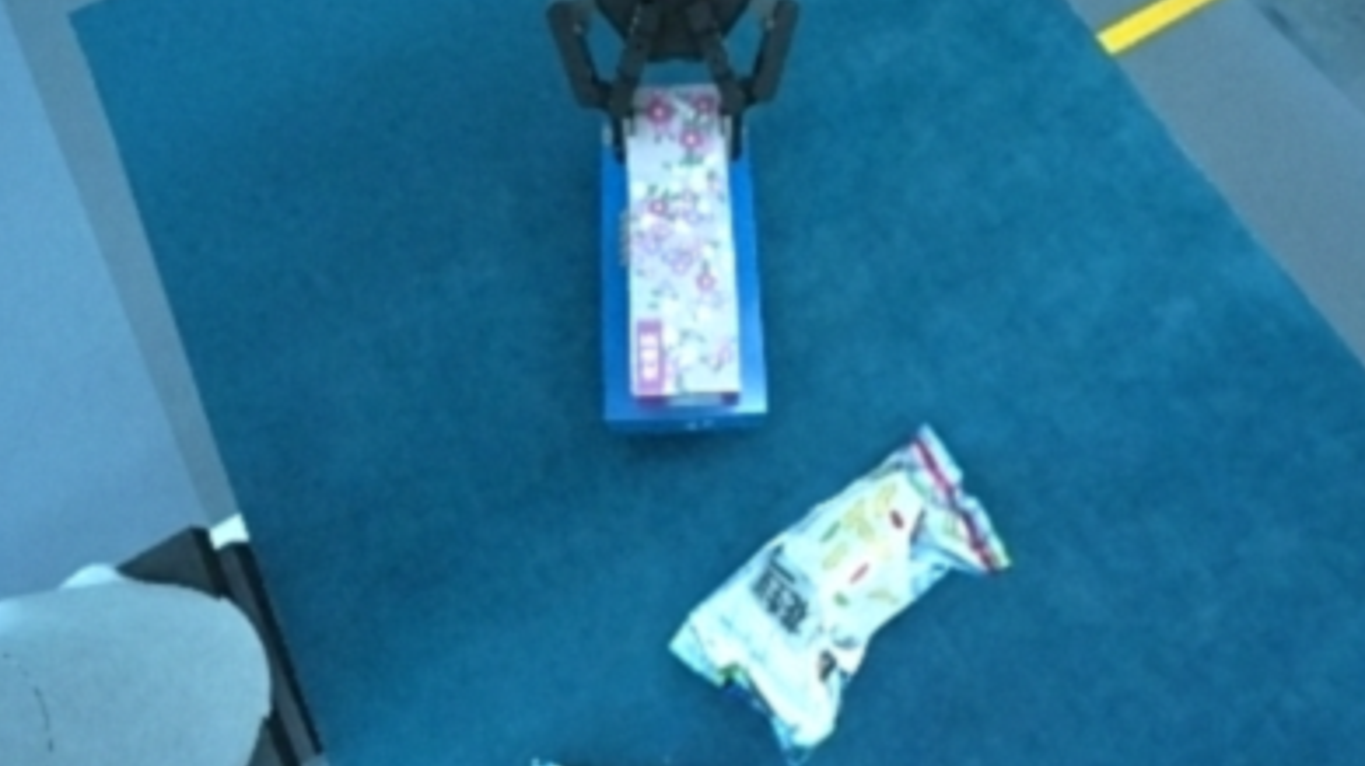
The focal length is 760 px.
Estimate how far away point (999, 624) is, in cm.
47.0
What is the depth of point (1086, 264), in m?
0.55
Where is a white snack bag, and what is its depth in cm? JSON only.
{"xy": [915, 522], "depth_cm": 43.5}
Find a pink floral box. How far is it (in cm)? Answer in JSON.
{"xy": [698, 292], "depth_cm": 42.1}
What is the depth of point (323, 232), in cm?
54.6
